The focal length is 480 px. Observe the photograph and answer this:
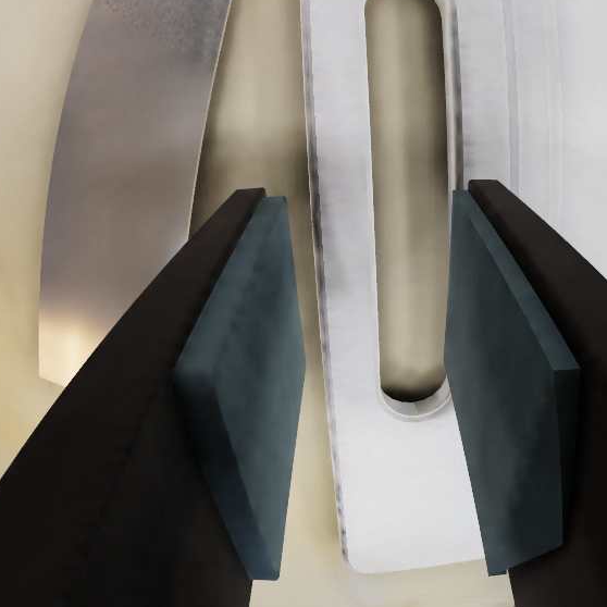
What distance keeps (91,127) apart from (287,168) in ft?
0.152

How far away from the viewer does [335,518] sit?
130 millimetres

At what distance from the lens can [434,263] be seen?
0.105m

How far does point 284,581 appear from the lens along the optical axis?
141 millimetres

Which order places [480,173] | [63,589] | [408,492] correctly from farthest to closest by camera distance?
1. [408,492]
2. [480,173]
3. [63,589]

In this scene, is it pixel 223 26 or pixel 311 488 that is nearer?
pixel 223 26

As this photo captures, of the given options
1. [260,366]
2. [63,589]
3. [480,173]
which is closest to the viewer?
[63,589]

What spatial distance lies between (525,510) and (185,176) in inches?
3.52

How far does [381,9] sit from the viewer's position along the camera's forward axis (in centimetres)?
9.0

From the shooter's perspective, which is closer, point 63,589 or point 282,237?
point 63,589

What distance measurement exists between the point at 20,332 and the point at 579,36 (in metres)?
0.159

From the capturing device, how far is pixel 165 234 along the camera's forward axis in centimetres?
10.2

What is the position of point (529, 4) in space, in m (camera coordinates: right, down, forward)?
(0.045, -0.062, 0.078)

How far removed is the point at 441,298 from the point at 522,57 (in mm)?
57

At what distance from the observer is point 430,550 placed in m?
0.117

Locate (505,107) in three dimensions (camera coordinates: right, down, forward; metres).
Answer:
(0.039, -0.039, 0.084)

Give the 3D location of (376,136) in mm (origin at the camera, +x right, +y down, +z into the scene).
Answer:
(15, -36, 99)

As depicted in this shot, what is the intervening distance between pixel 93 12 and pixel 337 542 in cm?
15.7

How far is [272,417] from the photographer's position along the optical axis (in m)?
0.048

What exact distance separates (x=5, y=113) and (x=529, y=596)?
14.5cm

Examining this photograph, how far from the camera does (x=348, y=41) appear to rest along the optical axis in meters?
0.082

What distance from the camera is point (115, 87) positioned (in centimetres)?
9.5
